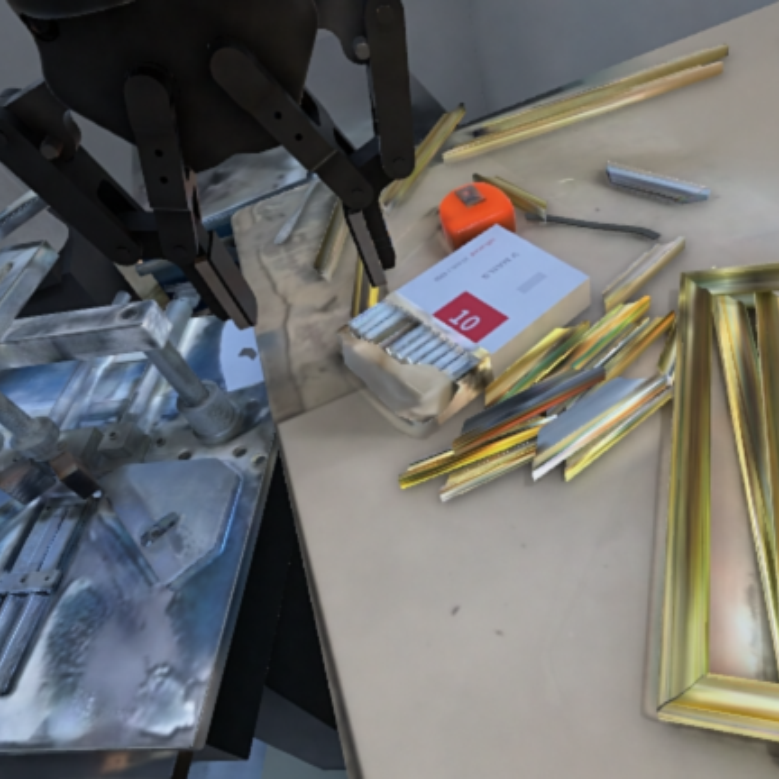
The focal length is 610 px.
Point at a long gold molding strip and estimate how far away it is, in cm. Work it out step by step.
Position in the image: (585, 110)
Edge pixels: (443, 157), (722, 64)
Apparent span = √((722 - 443)² + (157 - 64)²) = 294 px
True span ≈ 35.4 cm
Distance = focal length × true span / apparent span = 610 × 35.4 / 294 = 73.4 cm
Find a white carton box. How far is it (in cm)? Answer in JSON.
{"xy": [491, 323], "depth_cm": 48.4}
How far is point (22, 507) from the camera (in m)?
0.536
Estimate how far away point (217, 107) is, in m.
0.194
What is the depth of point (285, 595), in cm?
79.0
